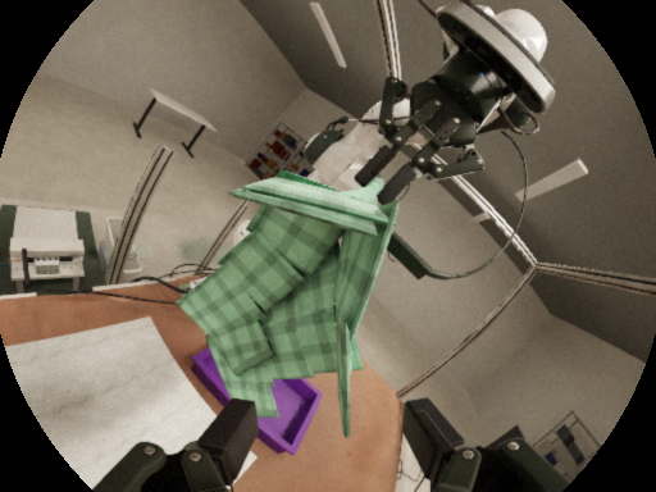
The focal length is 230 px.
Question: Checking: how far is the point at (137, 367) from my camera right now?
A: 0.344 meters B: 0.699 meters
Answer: A

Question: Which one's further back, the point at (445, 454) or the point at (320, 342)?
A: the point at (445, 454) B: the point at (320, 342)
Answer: B

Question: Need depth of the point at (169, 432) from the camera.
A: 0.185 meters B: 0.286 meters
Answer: B

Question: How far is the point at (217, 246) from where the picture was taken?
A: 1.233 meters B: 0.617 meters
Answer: A

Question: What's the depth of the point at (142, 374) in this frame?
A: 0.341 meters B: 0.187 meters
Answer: A

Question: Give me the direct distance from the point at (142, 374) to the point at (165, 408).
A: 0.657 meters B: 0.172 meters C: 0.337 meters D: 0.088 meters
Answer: D

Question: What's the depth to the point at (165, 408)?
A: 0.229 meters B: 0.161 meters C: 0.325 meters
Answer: C

